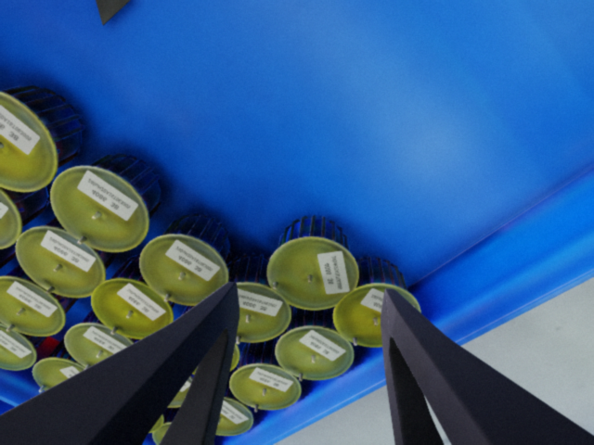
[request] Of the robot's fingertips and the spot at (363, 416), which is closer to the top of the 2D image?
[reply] The robot's fingertips.
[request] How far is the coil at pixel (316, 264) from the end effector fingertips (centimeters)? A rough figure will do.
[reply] Around 2cm.
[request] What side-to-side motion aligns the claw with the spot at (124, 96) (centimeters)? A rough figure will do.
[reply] Left 7cm.
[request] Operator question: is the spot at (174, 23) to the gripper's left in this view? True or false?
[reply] True.
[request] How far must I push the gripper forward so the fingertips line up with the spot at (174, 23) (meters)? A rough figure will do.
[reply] Around 0.05m.
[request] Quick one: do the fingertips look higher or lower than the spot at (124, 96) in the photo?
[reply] Lower.
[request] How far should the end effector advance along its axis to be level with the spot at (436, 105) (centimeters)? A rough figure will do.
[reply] Around 5cm.
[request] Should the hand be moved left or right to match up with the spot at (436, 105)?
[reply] Right.
